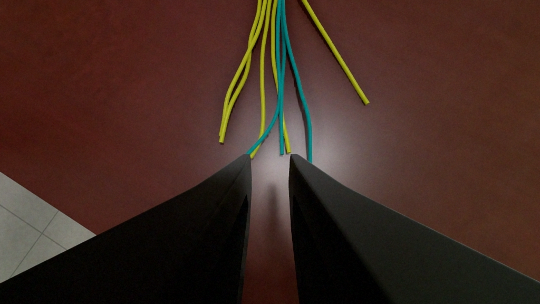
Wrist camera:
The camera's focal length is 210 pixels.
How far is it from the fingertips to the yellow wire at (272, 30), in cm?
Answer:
10.5 centimetres
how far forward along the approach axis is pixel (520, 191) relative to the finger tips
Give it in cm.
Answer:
3.0 centimetres
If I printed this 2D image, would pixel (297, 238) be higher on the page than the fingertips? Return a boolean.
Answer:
false
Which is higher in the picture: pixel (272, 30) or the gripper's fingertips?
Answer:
pixel (272, 30)
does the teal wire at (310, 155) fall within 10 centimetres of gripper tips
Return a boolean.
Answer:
true
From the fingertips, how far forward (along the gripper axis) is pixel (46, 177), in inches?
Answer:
1.4 inches
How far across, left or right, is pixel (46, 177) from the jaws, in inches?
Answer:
left by 5.2 inches
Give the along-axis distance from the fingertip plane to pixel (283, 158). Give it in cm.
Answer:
4.3 centimetres
